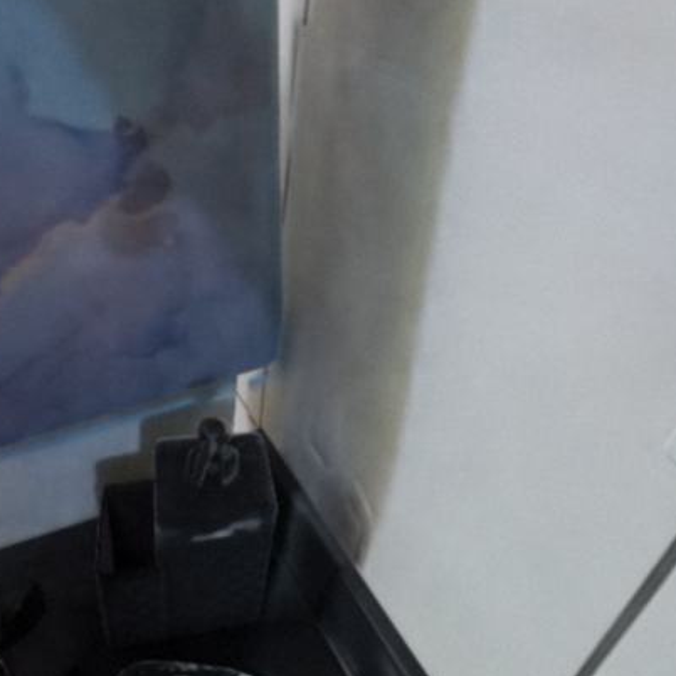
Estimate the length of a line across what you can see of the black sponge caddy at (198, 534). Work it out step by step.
Actual size ~ 11.7 cm
Endpoints: (97, 547), (273, 525)
Apparent size = sqrt((273 - 97)**2 + (547 - 525)**2) = 177 px
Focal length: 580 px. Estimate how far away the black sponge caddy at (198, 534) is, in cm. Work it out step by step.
Distance = focal length * actual size / apparent size = 580 * 11.7 / 177 = 38.3 cm
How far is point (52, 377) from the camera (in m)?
0.355
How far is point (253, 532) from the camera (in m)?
0.358
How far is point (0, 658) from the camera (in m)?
0.332
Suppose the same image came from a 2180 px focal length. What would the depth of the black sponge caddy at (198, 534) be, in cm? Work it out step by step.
Distance = focal length * actual size / apparent size = 2180 * 11.7 / 177 = 144.1 cm
